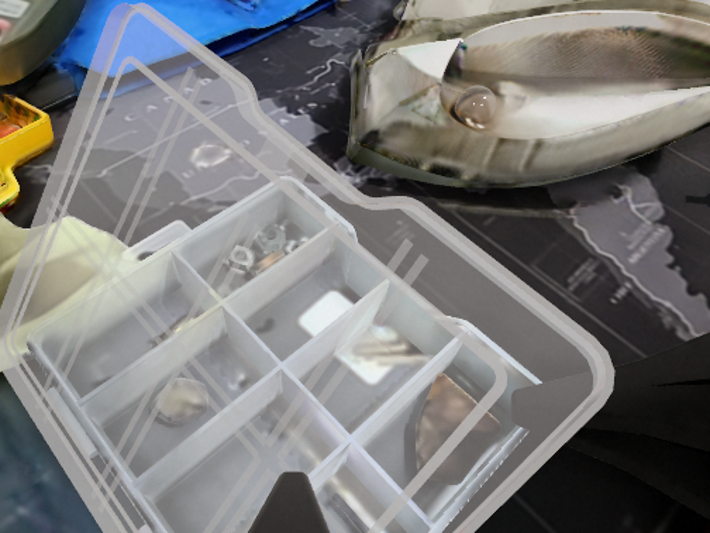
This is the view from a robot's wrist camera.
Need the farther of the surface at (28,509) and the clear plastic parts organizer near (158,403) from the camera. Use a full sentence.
In terms of distance to the camera, between the surface at (28,509) and the clear plastic parts organizer near (158,403) the larger belongs to the surface at (28,509).
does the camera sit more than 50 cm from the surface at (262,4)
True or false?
false
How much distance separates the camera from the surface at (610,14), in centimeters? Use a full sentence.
The surface at (610,14) lies at roughly 21.0 cm from the camera.
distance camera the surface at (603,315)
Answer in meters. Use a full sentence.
From the lens, the surface at (603,315) is about 0.224 m away.
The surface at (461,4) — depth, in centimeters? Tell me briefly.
The surface at (461,4) is at a depth of 27.8 cm.
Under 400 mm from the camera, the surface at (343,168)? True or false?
true
